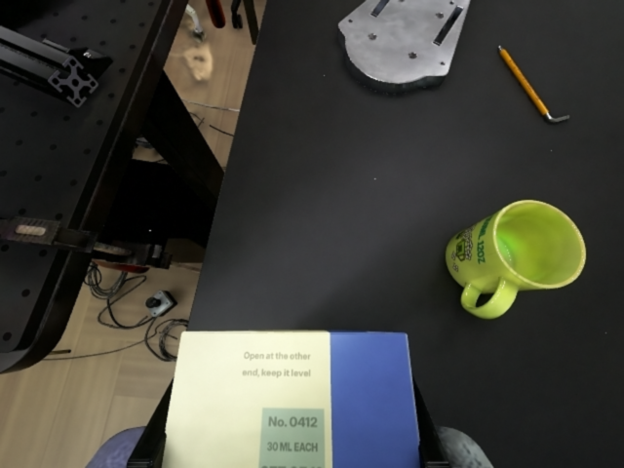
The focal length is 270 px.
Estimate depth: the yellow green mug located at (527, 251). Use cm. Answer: approximately 31.1 cm
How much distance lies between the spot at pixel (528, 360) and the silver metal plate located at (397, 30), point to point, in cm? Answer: approximately 49.7 cm
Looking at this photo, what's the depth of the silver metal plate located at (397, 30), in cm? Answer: approximately 42.4 cm
